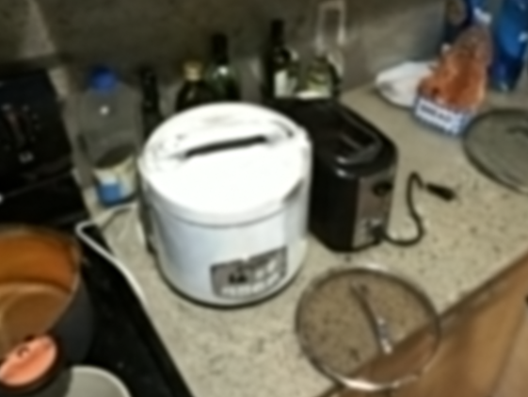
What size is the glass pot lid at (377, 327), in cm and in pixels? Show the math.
True size ≈ 22.7 cm
Edges: (296, 327), (440, 327)
Apparent size = 440 - 296 = 144 px
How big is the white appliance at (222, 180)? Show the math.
True size ≈ 32.5 cm
Edges: (219, 304), (225, 102)
Apparent size = √((225 - 219)² + (304 - 102)²) = 202 px
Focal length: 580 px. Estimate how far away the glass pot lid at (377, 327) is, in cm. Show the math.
Distance from the camera = focal length · true size / apparent size = 580 · 22.7 / 144 = 91.4 cm
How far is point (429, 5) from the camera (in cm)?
152.2
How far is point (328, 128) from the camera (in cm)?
103.4
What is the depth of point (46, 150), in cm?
91.8
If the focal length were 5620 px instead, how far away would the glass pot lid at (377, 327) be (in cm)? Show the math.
Distance from the camera = focal length · true size / apparent size = 5620 · 22.7 / 144 = 885.9 cm
